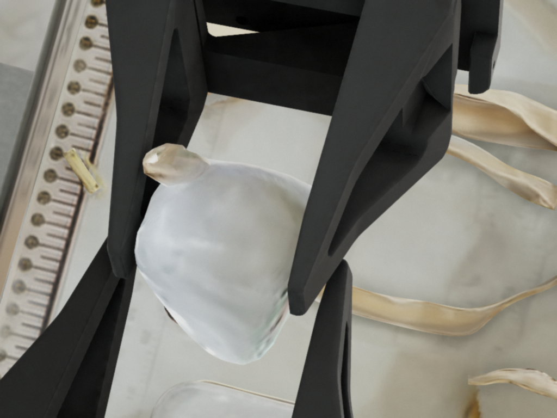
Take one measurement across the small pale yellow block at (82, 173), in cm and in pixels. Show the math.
True size ≈ 2.1 cm
Edges: (68, 150), (94, 191)
Apparent size = √((94 - 68)² + (191 - 150)²) = 49 px
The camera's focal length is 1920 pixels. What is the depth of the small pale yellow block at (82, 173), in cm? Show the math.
Distance = focal length · true size / apparent size = 1920 · 2.1 / 49 = 82.3 cm
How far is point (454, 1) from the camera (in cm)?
45.6
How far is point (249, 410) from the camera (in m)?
0.71
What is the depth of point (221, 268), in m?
0.45
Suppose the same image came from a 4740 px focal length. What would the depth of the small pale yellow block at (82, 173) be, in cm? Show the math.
Distance = focal length · true size / apparent size = 4740 · 2.1 / 49 = 203.1 cm
